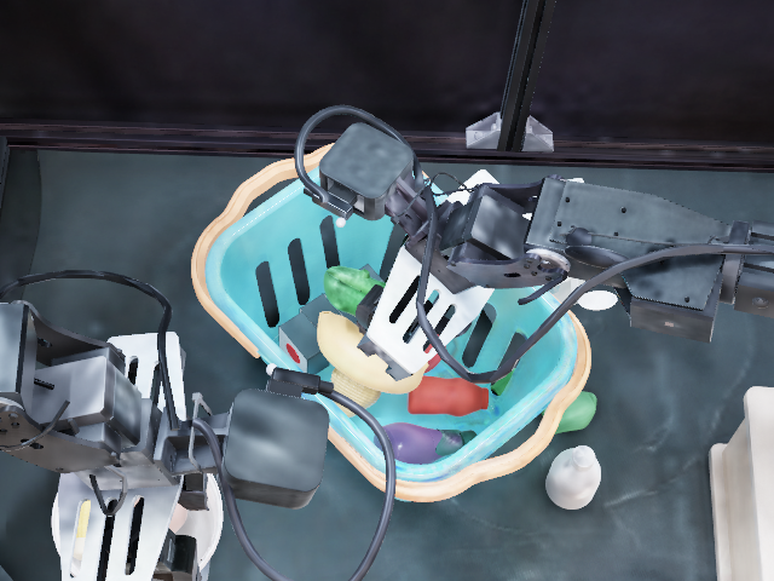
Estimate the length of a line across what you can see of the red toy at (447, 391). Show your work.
True size ≈ 2.7 cm
Edges: (447, 415), (448, 379)
Apparent size = sqrt((448 - 447)^2 + (415 - 379)^2) = 36 px
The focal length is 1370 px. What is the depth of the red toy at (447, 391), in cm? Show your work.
Depth = focal length * true size / apparent size = 1370 * 2.7 / 36 = 102.8 cm
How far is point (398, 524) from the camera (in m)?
1.01
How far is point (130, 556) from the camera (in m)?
0.69
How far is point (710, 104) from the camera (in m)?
1.15
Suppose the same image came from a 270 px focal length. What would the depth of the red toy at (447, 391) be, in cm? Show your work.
Depth = focal length * true size / apparent size = 270 * 2.7 / 36 = 20.2 cm
